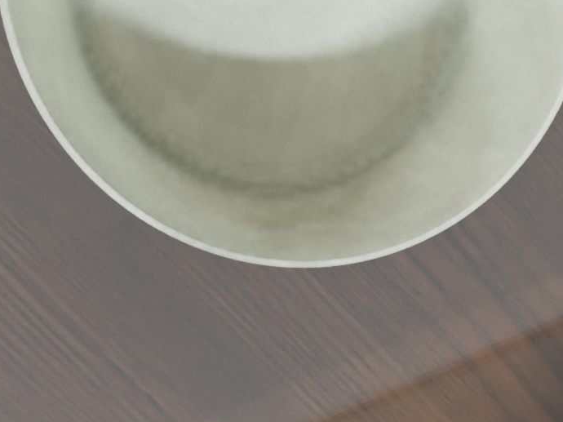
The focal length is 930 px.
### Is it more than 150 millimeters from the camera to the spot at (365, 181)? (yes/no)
Yes.

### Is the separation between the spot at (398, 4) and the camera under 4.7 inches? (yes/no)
No.

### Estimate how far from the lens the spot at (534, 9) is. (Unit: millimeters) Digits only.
206

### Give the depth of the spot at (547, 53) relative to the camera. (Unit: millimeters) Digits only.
200

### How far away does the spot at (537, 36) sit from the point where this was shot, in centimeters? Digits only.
20.4

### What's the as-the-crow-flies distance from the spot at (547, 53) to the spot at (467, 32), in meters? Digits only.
0.033

